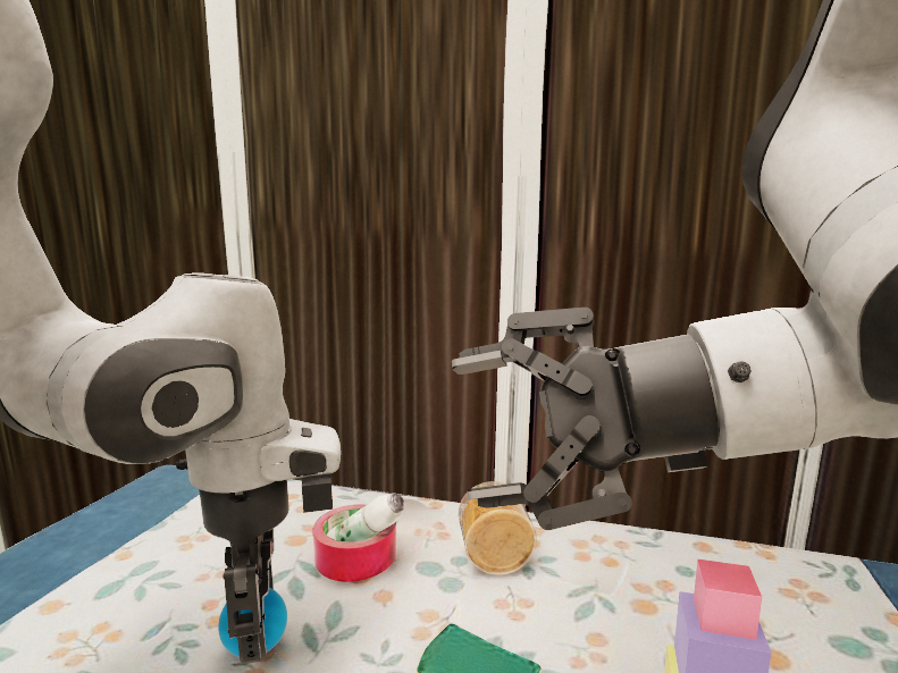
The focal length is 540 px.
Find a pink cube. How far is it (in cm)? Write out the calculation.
Pixel: (718, 612)
Edges: (722, 634), (731, 564)
Apparent span = sqrt((731 - 722)^2 + (634 - 564)^2) = 71 px
True span ≈ 4.8 cm
Distance from the camera = focal length * true span / apparent span = 540 * 4.8 / 71 = 36.5 cm
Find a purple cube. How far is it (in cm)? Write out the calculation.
Pixel: (713, 672)
Edges: (674, 645), (770, 659)
Apparent span = sqrt((770 - 674)^2 + (659 - 645)^2) = 97 px
True span ≈ 7.2 cm
Distance from the camera = focal length * true span / apparent span = 540 * 7.2 / 97 = 40.1 cm
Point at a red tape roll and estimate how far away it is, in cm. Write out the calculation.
Pixel: (380, 552)
Edges: (313, 545), (396, 540)
Apparent span = sqrt((396 - 313)^2 + (545 - 540)^2) = 83 px
True span ≈ 9.7 cm
Distance from the camera = focal length * true span / apparent span = 540 * 9.7 / 83 = 63.1 cm
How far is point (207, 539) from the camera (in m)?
0.712
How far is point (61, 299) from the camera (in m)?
0.419
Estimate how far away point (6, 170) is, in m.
0.343
